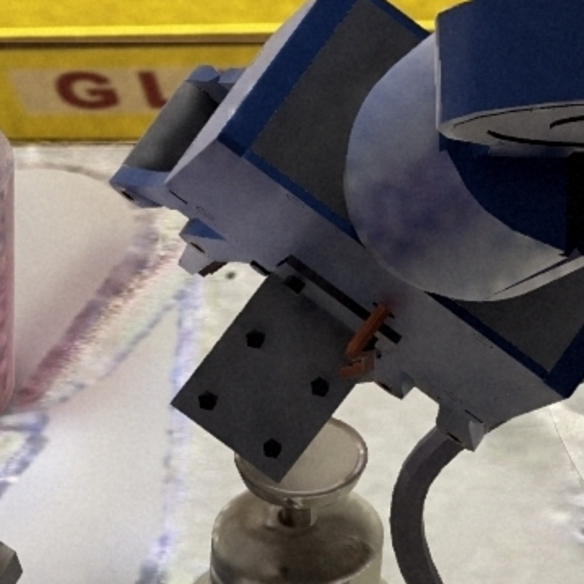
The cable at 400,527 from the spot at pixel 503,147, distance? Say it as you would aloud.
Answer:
thirty-five centimetres
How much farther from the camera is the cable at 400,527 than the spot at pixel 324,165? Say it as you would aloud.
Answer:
twenty-two centimetres
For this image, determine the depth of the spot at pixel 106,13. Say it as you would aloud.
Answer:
one hundred thirty-seven centimetres
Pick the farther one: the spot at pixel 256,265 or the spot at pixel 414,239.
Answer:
the spot at pixel 256,265
